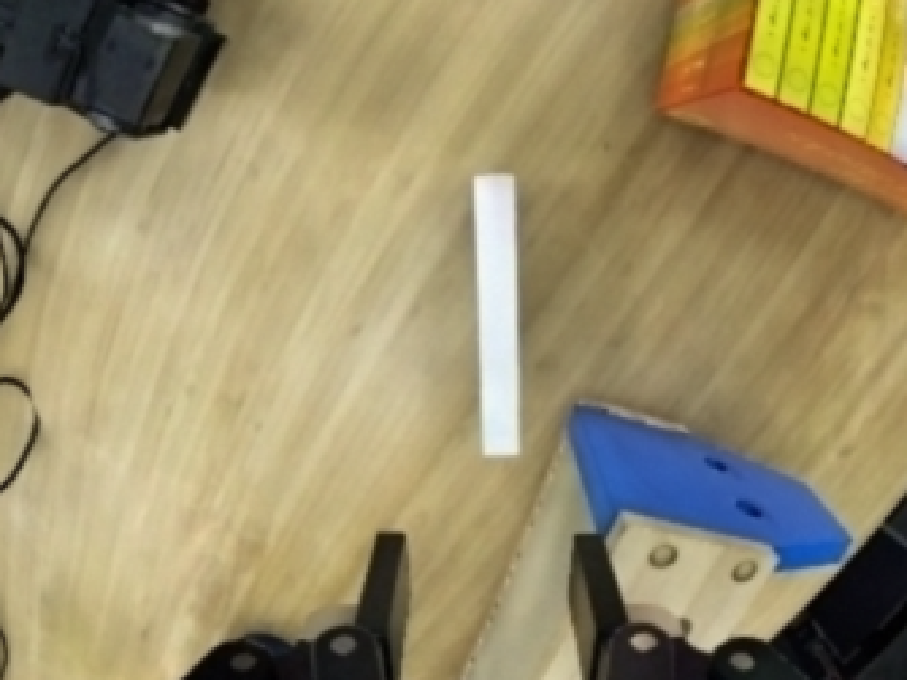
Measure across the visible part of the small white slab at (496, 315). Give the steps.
True size ≈ 10.0 cm
Opposite edges: (494, 173), (499, 455)
Size in pixels = sqrt((499 - 494)^2 + (455 - 173)^2) = 282 px
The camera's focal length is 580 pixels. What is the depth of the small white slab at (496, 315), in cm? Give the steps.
Distance from the camera = focal length * true size / size in pixels = 580 * 10.0 / 282 = 20.6 cm
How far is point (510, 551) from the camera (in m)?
0.340
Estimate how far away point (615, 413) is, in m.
0.294
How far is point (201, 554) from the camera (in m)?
0.348
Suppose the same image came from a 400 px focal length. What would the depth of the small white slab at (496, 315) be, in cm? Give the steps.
Distance from the camera = focal length * true size / size in pixels = 400 * 10.0 / 282 = 14.2 cm
